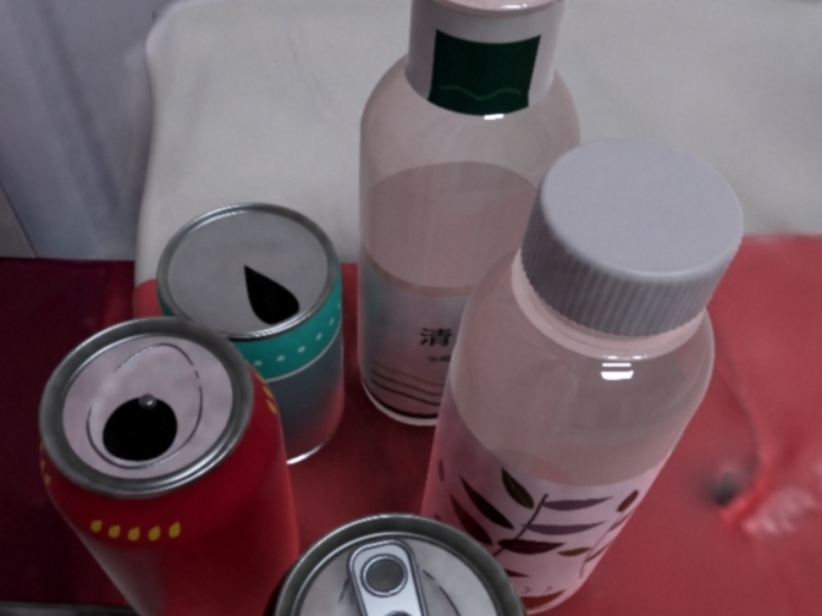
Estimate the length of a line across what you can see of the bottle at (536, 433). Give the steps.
Real size ≈ 5.9 cm
Endpoints: (441, 402), (657, 474)
Size in pixels = sqrt((657 - 441)^2 + (474 - 402)^2) = 228 px
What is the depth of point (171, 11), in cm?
50.2
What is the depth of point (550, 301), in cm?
16.4
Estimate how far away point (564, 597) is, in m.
0.273
